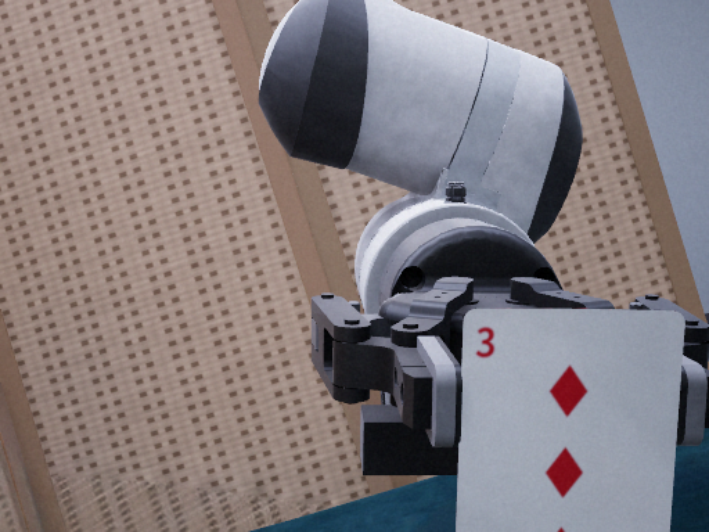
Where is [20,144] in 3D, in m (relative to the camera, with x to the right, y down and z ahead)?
(-0.477, -0.173, 1.112)

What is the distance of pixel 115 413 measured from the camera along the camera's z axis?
3.661ft

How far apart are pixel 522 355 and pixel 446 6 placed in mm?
987

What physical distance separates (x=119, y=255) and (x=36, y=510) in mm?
389

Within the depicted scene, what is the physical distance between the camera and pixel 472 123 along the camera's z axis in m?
0.409

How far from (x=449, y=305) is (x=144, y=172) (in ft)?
2.972

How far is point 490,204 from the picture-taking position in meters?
0.423

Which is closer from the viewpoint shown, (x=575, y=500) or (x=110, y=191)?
(x=575, y=500)

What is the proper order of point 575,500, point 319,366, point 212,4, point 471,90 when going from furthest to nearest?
point 212,4 > point 471,90 > point 319,366 > point 575,500

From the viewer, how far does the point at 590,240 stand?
112.7 cm

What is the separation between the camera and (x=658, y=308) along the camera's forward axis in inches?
11.00

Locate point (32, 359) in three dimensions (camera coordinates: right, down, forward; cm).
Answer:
(-46.5, 13.5, 112.6)

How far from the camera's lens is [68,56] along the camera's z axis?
3.602ft

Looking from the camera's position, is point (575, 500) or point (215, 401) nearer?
point (575, 500)

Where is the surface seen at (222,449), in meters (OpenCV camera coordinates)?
(-0.188, 0.261, 1.109)

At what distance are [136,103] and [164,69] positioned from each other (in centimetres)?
6.0

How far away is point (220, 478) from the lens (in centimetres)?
111.1

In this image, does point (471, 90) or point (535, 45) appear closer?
point (471, 90)

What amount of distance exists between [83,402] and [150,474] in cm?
14.1

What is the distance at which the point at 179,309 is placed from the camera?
110.0 cm

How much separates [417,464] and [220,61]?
0.849 meters

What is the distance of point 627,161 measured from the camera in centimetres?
113.0

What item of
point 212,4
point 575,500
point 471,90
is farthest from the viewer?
point 212,4
